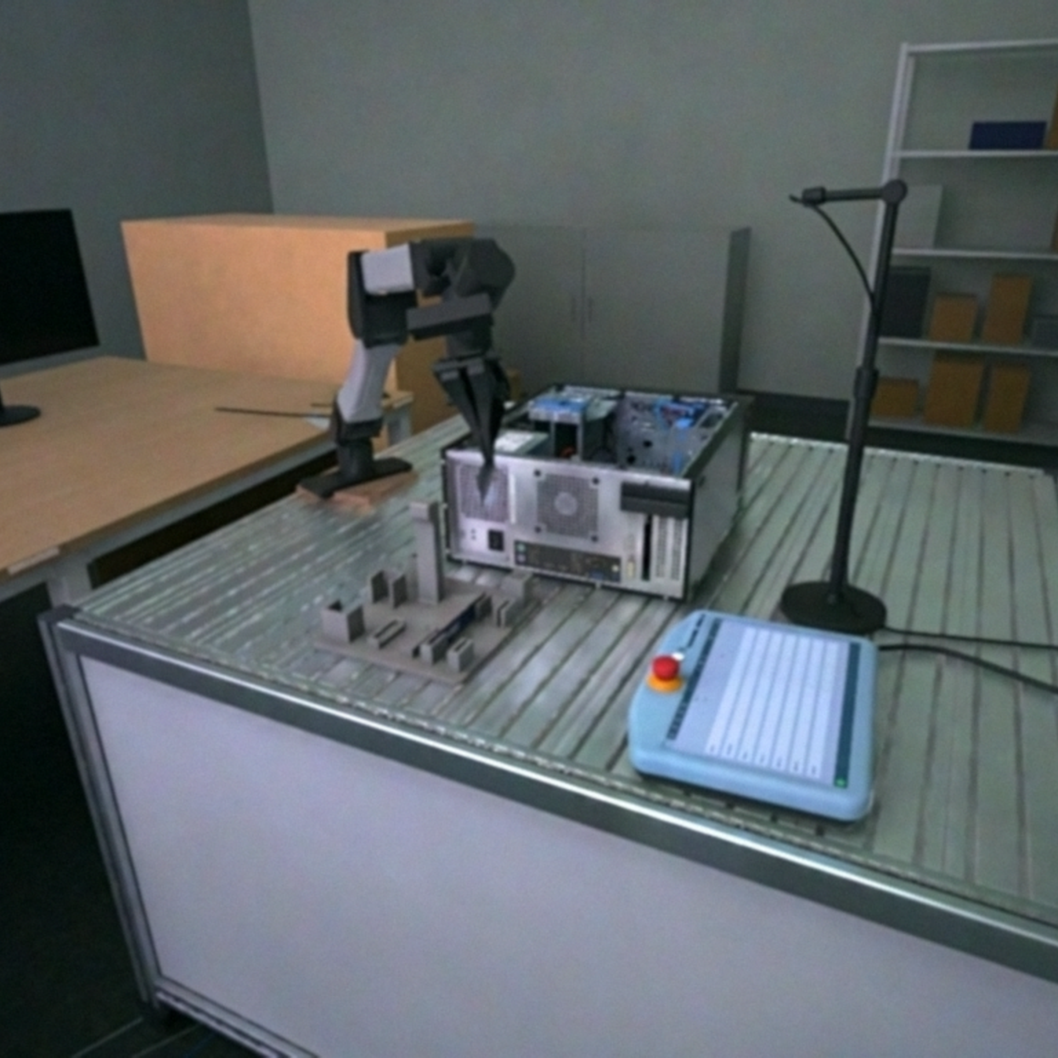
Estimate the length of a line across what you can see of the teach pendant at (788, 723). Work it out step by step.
Physical size ≈ 22.9 cm
Endpoints: (633, 696), (874, 738)
Size in pixels = √((874 − 633)² + (738 − 696)²) = 245 px
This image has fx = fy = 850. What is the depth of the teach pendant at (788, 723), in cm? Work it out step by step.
Depth = focal length × physical size ÷ size in pixels = 850 × 22.9 ÷ 245 = 79.4 cm
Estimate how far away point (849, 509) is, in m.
1.042
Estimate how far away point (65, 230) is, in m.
2.157
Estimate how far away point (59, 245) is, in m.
2.152
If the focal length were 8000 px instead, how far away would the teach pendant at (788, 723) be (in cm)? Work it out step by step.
Depth = focal length × physical size ÷ size in pixels = 8000 × 22.9 ÷ 245 = 747.8 cm
